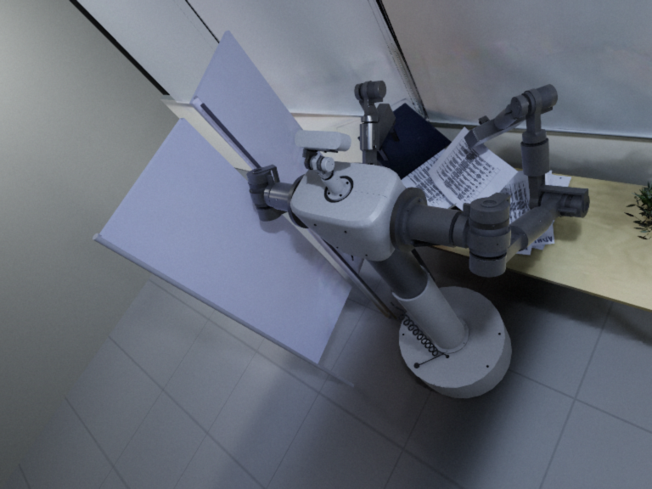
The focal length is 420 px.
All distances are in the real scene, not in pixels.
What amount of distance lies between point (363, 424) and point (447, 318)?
907 millimetres

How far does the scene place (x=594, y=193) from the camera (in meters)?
1.562

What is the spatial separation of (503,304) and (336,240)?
1423mm

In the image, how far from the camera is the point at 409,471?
2.089m

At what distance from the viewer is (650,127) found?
4.475ft

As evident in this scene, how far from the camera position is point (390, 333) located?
2.508 metres

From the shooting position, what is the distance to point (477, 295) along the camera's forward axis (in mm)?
2083

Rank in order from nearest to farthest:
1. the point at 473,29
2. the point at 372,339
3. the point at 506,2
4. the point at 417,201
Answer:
1. the point at 417,201
2. the point at 506,2
3. the point at 473,29
4. the point at 372,339

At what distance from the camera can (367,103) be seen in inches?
59.40

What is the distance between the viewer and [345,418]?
2378 millimetres

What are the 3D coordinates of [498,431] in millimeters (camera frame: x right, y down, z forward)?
(816, 884, 1993)

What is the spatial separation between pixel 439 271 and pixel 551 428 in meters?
0.991

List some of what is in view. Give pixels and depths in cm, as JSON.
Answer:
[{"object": "green plant", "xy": [648, 193], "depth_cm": 136.0}]

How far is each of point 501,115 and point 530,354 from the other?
4.502 ft

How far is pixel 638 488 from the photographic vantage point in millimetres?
1670

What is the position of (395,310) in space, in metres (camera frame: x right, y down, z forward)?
(0.421, 0.400, 2.568)

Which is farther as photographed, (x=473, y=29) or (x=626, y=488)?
(x=626, y=488)

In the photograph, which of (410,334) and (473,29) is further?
(410,334)
